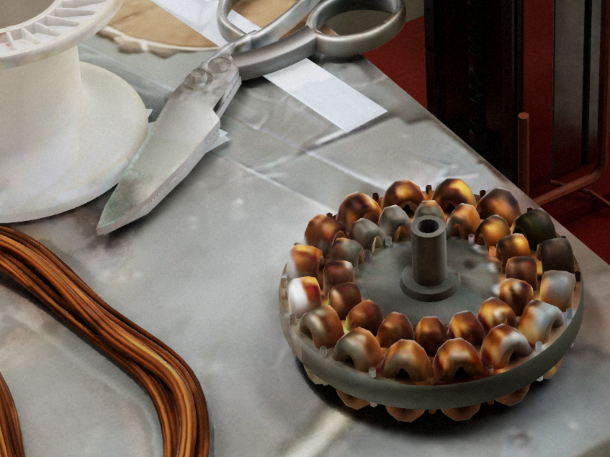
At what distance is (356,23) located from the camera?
2594mm

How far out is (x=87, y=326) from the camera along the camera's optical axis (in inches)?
40.50

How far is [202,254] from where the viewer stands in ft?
3.519

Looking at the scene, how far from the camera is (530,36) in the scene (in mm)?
1912

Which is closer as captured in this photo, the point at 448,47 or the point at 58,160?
the point at 58,160

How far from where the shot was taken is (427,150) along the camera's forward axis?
112.6 centimetres

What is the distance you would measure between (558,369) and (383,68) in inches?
50.61

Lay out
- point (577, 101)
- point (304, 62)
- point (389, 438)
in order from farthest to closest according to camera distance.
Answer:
point (577, 101)
point (304, 62)
point (389, 438)

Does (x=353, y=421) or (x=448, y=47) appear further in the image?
(x=448, y=47)

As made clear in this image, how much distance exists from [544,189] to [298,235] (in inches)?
39.87

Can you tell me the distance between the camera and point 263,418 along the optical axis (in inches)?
38.62

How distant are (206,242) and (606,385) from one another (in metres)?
0.213

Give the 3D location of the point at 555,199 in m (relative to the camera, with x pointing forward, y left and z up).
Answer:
(2.003, -0.225, 0.026)

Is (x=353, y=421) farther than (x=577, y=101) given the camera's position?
No

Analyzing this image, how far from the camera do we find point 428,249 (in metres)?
0.981

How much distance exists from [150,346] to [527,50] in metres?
0.967

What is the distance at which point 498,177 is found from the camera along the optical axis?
3.627 ft

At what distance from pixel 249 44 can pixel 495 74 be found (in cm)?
86.4

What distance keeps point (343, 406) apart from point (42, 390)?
0.448ft

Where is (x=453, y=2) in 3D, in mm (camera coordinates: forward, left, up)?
(2013, -134, 204)

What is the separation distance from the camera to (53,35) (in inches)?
41.78

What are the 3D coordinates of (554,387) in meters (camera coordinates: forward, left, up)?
(0.986, -0.110, -0.070)

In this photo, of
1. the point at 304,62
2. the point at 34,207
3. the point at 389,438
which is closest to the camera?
the point at 389,438
